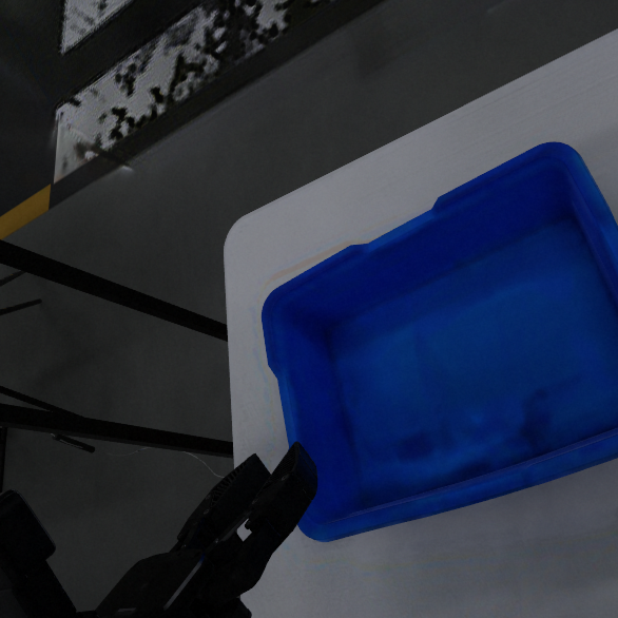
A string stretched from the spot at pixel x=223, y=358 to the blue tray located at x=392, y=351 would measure 123.3 centimeters.
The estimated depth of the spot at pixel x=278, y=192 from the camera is 185.6 centimeters.
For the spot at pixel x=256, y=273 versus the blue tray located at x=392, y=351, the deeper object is the spot at pixel x=256, y=273.
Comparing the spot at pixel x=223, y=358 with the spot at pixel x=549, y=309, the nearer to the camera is the spot at pixel x=549, y=309.
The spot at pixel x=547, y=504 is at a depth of 49.8 centimeters.
